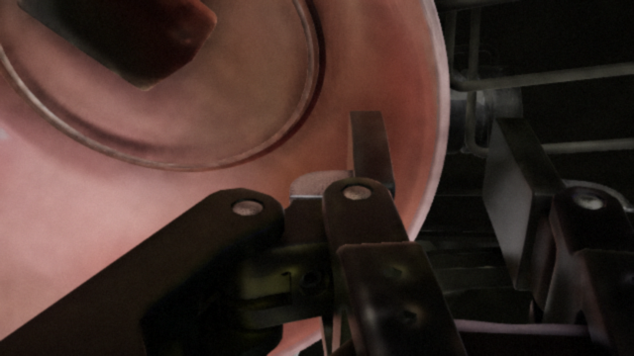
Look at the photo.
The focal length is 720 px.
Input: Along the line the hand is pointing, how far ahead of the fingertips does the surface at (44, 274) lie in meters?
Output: 0.007m
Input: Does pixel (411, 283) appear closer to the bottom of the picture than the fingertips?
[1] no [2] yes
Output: 2
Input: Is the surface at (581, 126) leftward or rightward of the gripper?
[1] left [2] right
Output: 2
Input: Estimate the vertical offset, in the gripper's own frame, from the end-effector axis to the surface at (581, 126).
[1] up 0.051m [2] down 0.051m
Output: 2
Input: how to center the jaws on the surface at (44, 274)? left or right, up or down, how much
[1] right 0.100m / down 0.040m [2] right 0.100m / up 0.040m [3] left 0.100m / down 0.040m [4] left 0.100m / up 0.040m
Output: 3
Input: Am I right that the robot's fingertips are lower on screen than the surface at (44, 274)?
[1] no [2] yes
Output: 1
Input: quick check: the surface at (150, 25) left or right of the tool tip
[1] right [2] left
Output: 2
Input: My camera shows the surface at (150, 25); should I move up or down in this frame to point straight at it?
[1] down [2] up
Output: 2
